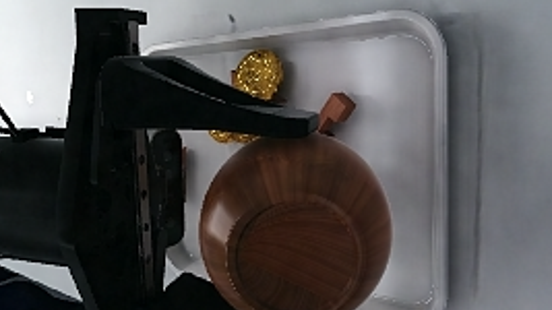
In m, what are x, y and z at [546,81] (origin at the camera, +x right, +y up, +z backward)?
(0.125, 0.034, -0.239)

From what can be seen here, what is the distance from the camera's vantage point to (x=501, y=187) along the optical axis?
25.8cm

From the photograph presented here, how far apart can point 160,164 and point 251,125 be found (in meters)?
0.123

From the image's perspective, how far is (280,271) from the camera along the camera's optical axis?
176 mm

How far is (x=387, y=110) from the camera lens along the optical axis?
28.8cm

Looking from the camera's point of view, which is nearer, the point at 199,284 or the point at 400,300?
the point at 199,284

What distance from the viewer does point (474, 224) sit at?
0.882 ft

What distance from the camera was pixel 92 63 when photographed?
207 mm

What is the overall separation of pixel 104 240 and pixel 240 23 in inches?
7.19

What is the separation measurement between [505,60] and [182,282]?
187 millimetres

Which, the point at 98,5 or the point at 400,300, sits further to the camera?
the point at 98,5

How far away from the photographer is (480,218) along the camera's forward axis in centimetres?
26.6

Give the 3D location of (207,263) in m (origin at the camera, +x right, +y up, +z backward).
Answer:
(-0.025, -0.040, -0.186)

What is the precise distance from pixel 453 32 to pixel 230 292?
6.79 inches

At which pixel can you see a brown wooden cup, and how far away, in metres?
(290,201), 0.171 metres

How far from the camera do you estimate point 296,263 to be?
17.5cm

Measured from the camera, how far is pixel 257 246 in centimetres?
17.5
